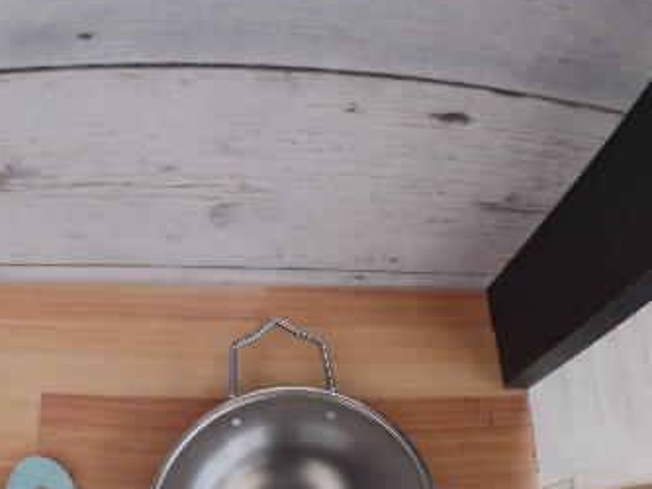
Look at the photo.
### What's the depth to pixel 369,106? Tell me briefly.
Around 16.5 centimeters.

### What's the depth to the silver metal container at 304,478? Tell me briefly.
Around 20.8 centimeters.

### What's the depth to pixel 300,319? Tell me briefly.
Around 24.6 centimeters.

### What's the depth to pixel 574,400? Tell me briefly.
Around 25.1 centimeters.

